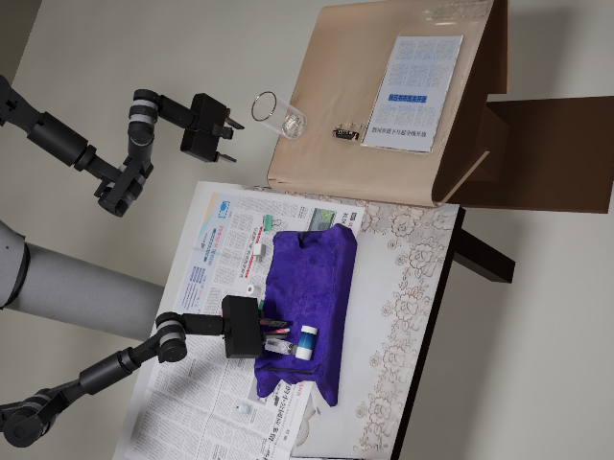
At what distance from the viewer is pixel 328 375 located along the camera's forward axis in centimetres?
182.6

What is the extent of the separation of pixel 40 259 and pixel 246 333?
60.5cm

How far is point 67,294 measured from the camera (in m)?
2.122

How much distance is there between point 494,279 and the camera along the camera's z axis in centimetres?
212.6

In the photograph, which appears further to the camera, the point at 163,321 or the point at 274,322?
the point at 274,322

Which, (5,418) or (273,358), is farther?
(273,358)

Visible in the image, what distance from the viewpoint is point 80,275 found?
7.077 feet

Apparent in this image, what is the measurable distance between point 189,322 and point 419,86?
75.8 centimetres

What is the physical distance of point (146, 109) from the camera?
1.760 m

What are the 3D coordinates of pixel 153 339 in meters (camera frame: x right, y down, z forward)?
(-0.338, 0.241, 1.771)

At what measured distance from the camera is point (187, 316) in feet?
5.952

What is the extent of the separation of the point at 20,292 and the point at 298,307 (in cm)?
70.3

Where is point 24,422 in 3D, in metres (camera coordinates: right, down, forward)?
(-0.590, 0.402, 1.686)

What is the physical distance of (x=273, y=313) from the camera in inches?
79.29

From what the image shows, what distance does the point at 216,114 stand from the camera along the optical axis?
192.9cm

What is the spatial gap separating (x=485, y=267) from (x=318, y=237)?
0.429 metres

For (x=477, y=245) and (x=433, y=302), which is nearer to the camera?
(x=433, y=302)
